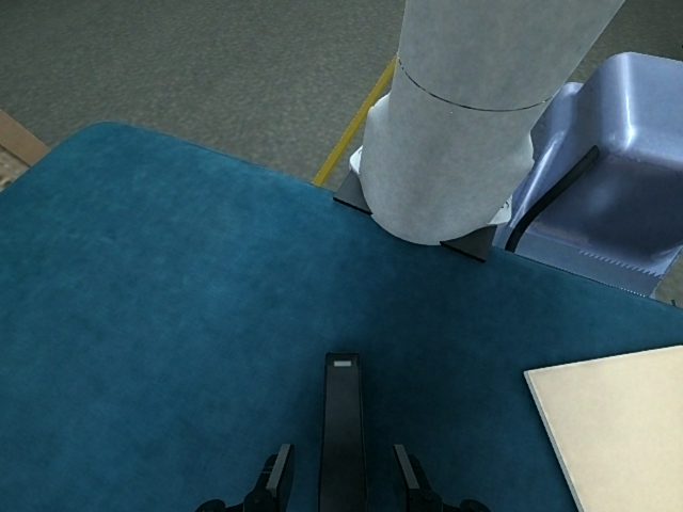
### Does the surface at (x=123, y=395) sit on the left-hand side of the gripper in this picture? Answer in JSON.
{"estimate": true}

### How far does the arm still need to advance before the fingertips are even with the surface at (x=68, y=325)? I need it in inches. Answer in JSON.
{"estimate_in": 3}

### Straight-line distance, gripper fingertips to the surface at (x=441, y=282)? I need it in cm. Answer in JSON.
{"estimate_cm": 17}

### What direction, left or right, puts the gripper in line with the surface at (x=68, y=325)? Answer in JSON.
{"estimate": "left"}

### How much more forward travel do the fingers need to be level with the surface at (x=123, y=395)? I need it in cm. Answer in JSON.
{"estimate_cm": 6}

